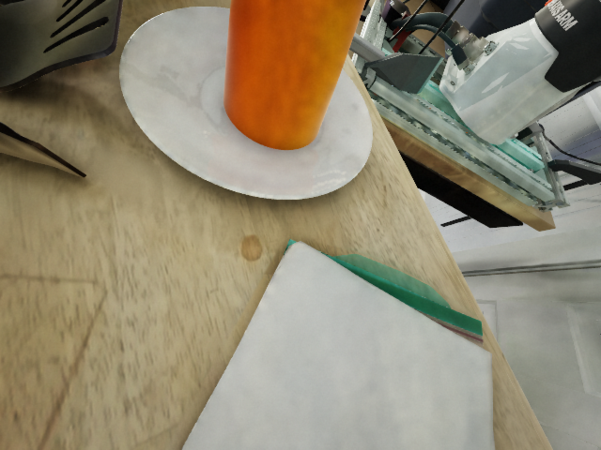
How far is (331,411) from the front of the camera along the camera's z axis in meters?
0.093

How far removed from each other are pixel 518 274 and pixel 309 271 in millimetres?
988

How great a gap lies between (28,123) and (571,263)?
110.1cm

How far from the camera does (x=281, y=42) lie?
0.082m

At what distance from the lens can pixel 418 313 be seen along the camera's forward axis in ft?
0.408

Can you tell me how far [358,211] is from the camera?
0.145 m

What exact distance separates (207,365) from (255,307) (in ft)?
0.104

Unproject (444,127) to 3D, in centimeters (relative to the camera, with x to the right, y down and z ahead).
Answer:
(24.5, -16.5, 31.4)

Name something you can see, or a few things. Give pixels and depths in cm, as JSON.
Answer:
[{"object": "green zip bag", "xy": [366, 269], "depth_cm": 12.8}, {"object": "white plate", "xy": [178, 89], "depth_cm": 12.0}]

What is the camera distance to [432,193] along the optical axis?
0.431m

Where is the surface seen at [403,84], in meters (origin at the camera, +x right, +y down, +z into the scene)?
(0.163, -0.223, 0.294)

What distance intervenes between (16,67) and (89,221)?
87 mm

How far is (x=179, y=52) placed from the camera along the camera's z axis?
0.417 ft

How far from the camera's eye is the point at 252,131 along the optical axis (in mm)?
124

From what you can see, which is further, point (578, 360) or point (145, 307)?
point (578, 360)

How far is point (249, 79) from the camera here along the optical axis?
99 mm

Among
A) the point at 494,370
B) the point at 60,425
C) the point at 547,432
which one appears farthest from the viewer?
the point at 547,432

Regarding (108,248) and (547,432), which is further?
(547,432)
